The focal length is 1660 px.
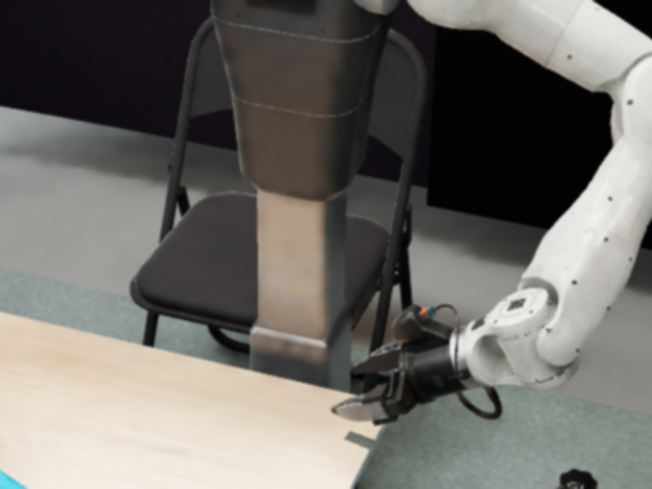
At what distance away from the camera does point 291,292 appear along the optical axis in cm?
225.5

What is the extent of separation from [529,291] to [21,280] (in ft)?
6.041

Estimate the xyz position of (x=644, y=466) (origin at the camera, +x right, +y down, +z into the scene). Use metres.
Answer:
(0.583, 0.406, 3.034)

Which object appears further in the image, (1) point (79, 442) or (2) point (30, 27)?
(2) point (30, 27)

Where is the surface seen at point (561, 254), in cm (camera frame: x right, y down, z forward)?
(26.5, 1.1, 186.1)

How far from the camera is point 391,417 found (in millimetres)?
1923

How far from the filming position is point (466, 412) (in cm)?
315.8

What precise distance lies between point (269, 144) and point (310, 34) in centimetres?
18.2

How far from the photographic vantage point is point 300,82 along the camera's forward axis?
6.675ft

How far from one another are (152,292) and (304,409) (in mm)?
598

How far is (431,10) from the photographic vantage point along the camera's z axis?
1914mm

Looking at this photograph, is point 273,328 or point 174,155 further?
point 174,155

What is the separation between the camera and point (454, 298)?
3473mm

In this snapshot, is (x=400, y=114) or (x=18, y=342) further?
(x=400, y=114)

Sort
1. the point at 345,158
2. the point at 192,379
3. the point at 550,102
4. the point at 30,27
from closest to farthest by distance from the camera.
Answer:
the point at 345,158 → the point at 192,379 → the point at 550,102 → the point at 30,27

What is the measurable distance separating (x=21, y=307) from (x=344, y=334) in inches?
49.63

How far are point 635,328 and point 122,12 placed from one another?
4.127 ft

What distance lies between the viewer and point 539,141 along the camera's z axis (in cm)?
330.4

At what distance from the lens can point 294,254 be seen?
2.218 metres

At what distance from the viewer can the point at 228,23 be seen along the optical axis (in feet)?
6.620

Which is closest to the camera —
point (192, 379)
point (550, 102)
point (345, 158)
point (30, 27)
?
point (345, 158)

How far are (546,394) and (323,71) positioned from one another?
4.474 feet

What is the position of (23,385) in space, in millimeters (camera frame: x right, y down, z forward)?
(-410, 191, 2243)
